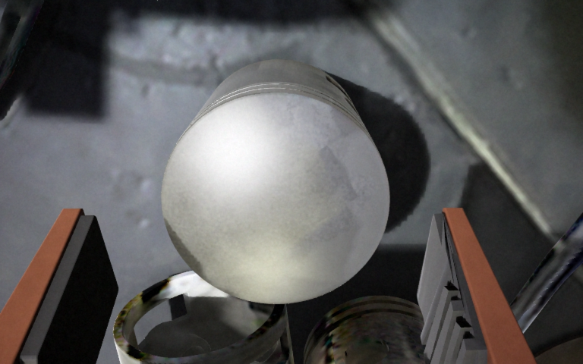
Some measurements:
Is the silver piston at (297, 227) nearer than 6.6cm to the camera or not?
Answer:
no
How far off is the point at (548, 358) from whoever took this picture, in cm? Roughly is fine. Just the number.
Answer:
22
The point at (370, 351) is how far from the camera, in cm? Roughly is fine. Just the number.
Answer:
19
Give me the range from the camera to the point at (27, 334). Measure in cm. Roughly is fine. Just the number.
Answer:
9
